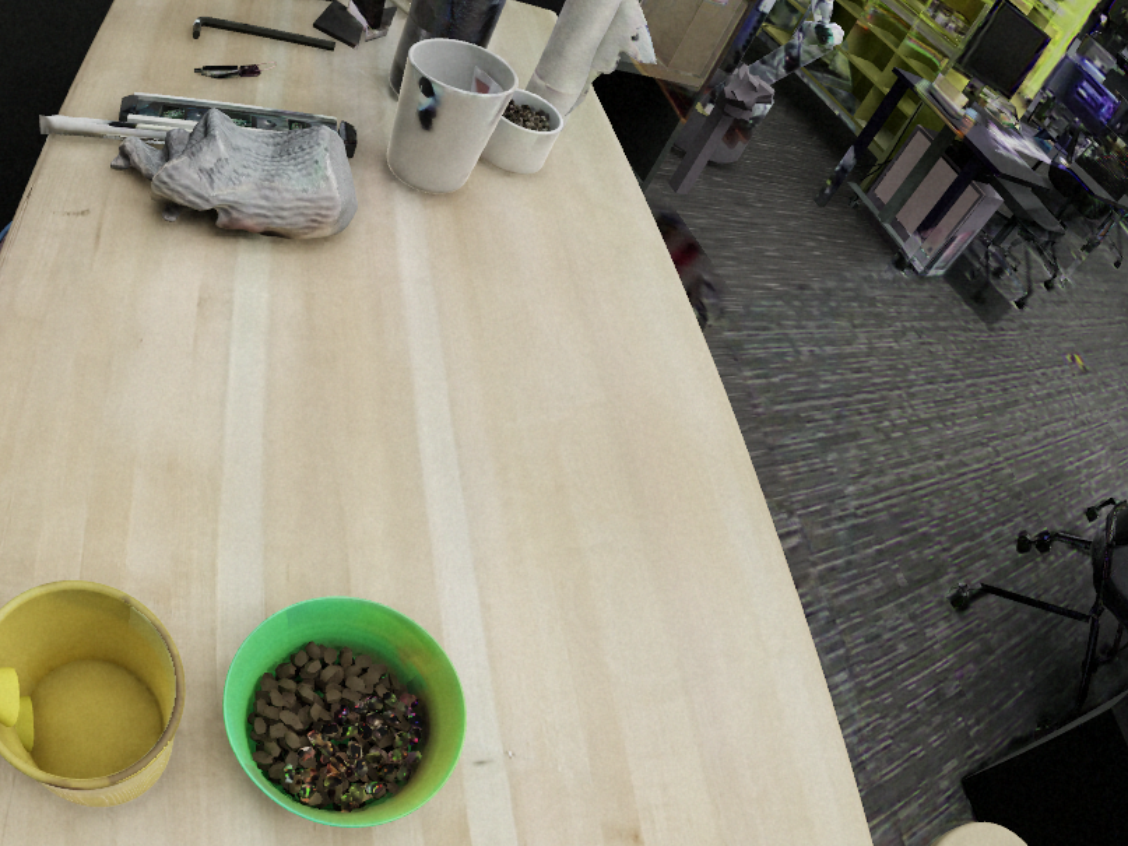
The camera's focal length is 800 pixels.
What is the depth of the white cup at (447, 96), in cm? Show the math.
Actual size ≈ 14.3 cm
Opposite edges: (401, 181), (476, 44)
Apparent size = sqrt((476 - 401)^2 + (181 - 44)^2) = 156 px
Distance = focal length * actual size / apparent size = 800 * 14.3 / 156 = 73.3 cm
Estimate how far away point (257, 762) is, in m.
0.35
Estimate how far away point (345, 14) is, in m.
0.90
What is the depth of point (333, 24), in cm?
87.7
